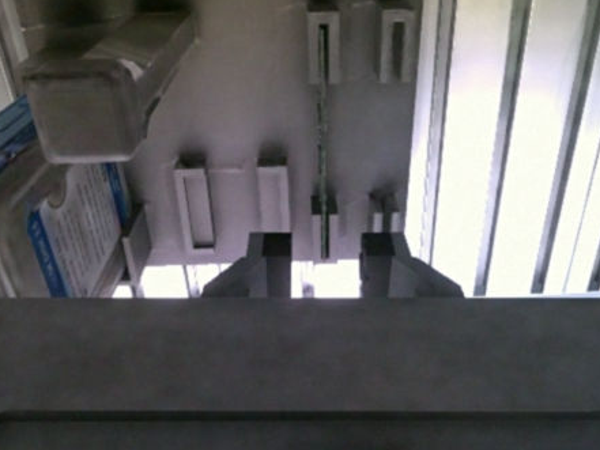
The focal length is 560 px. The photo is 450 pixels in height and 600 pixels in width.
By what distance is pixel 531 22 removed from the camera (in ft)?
0.981

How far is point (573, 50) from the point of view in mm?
307

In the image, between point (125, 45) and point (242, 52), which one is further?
point (242, 52)

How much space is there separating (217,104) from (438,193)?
0.149m

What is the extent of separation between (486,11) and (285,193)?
0.485ft

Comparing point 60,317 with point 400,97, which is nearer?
point 60,317

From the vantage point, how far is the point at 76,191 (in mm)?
258

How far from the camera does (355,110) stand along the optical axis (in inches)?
12.40

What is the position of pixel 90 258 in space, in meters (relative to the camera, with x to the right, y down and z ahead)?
(-0.102, 0.016, 0.270)

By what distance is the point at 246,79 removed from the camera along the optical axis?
1.000ft

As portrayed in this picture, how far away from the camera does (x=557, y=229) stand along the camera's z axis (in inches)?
14.44

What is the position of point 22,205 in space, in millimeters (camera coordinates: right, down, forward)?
(-105, -7, 210)

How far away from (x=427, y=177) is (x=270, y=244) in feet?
0.668

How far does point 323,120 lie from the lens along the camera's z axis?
286 millimetres

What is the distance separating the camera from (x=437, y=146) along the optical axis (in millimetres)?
348

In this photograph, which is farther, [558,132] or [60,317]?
[558,132]

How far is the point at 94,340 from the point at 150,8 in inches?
8.27
